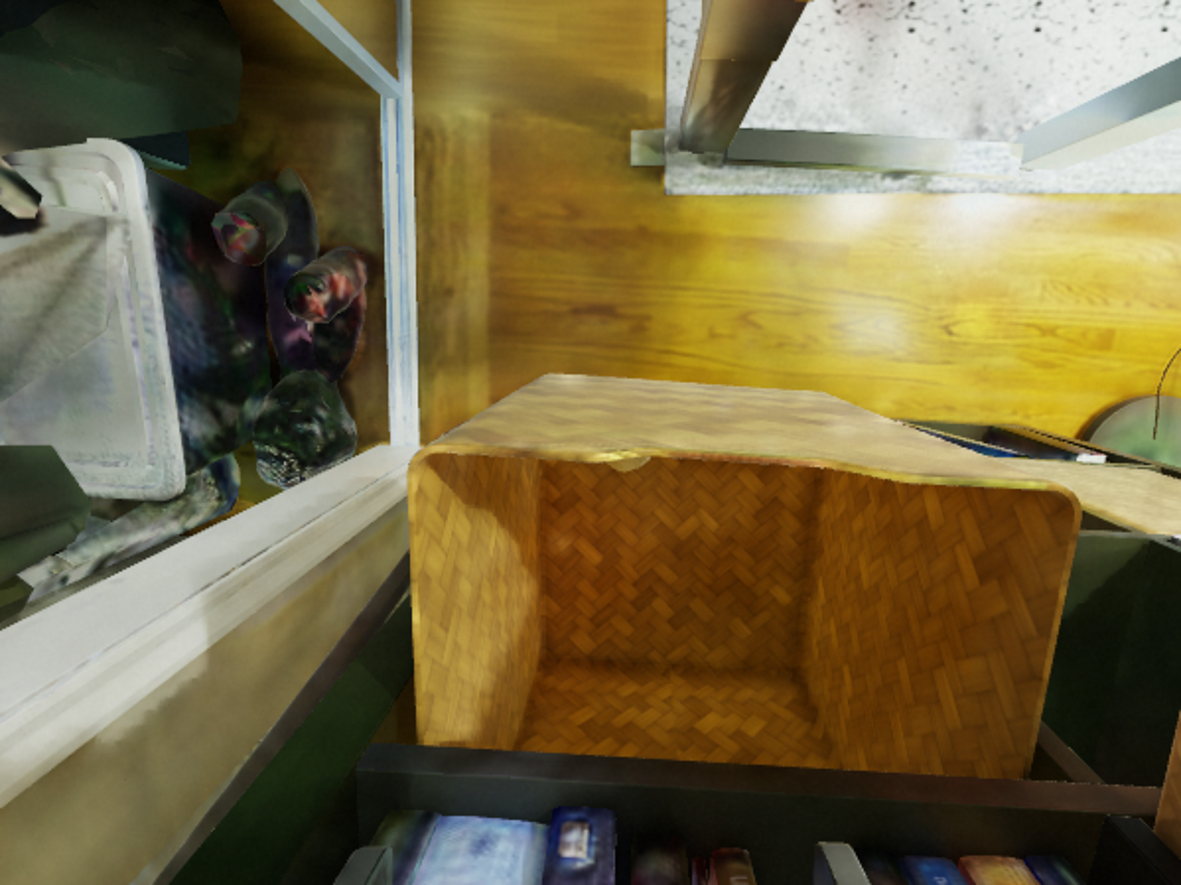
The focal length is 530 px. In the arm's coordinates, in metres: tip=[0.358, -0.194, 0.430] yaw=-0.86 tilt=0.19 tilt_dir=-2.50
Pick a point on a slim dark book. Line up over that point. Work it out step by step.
Slim dark book: at (1069, 884)
Spot straight below the gripper: (630, 441)
Gap right in the picture ≈ 0.192 m
Gap up in the picture ≈ -0.125 m
Picture right, in the arm's axes = (cos(yaw), sin(yaw)) = (cos(-0.86), sin(-0.86)) = (0.652, -0.758)
Picture up, in the arm's axes = (-sin(yaw), cos(yaw)) = (0.758, 0.652)
Move = gap right * picture right + gap up * picture up = 0.192 * (0.652, -0.758) + (-0.125) * (0.758, 0.652) = (0.030, -0.227) m
New position = tip + move = (0.358, -0.194) + (0.030, -0.227) = (0.388, -0.421) m
Length of the move = sqrt(0.030^2 + (-0.227)^2) = 0.229 m
Lined up to begin with (within 0.02 m)? 0.229 >= 0.02, so no
